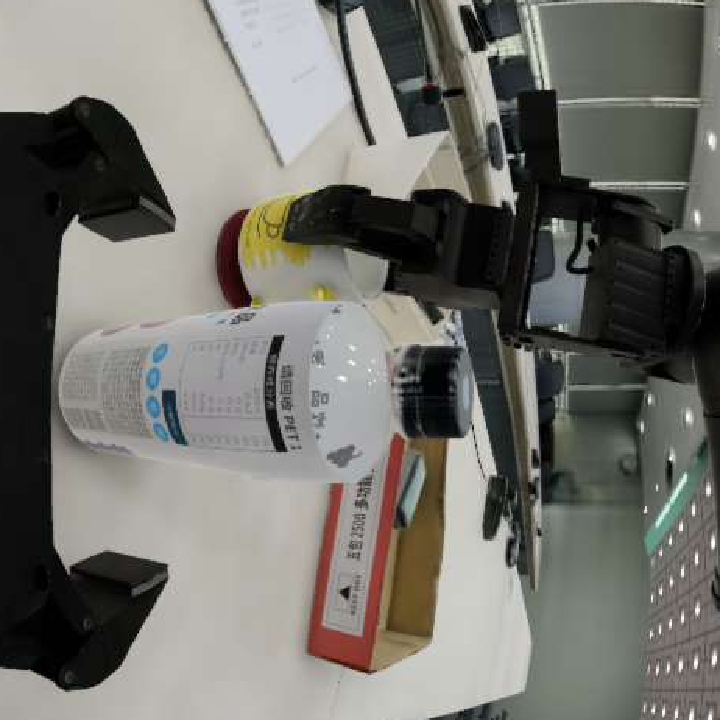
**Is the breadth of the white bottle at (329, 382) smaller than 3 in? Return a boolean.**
True

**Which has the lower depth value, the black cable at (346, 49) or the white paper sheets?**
The white paper sheets.

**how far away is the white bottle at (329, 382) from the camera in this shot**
5.2 in.

